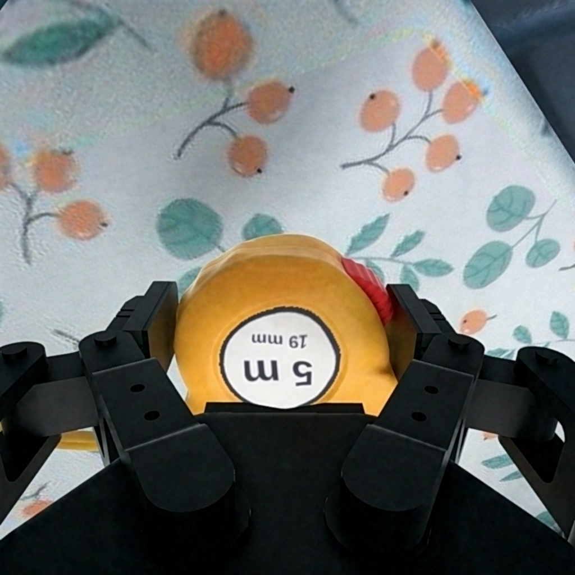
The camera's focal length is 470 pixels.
What's the z-distance of point (x=201, y=376) from the camera in centimeters? Round it. 14 centimetres
depth of point (x=267, y=309)
[centimeters] Round it. 13 centimetres
What's the z-distance of point (x=240, y=120) from the camera in centimeters? Round it. 23 centimetres
